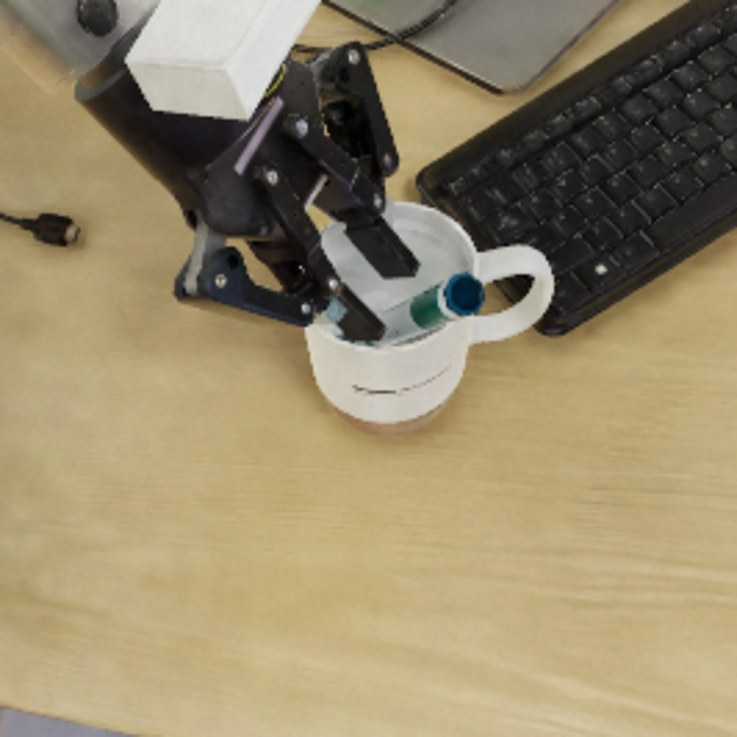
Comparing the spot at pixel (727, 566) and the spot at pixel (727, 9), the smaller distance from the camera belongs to the spot at pixel (727, 566).
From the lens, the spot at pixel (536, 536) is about 0.462 metres away.
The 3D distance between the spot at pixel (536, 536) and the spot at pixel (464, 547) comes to 0.039 metres.
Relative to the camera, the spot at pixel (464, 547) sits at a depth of 0.459 metres.
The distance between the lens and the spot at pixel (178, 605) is 0.443 metres.
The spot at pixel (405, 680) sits 0.424 metres from the camera.
